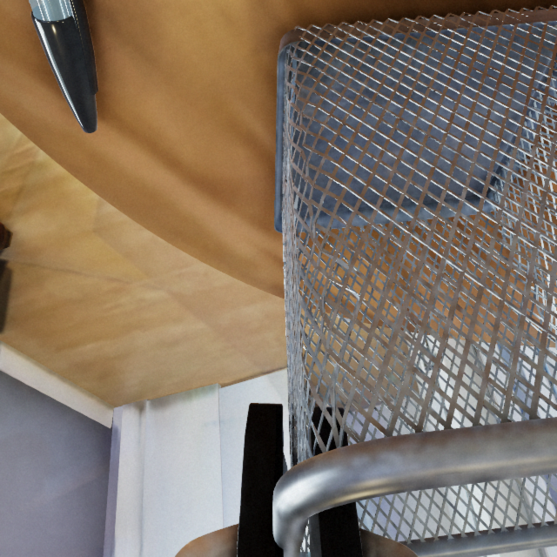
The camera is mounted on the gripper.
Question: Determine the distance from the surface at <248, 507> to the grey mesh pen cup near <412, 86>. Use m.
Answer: Roughly 0.083 m in a straight line.

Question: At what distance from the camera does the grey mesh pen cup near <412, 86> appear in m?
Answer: It's about 0.111 m away.

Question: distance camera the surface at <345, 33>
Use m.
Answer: 0.125 m.

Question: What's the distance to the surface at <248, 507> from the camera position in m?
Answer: 0.098 m from the camera.

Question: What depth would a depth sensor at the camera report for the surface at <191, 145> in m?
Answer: The camera is 0.161 m from the surface at <191, 145>.

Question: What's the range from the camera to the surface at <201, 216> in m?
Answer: About 0.187 m.

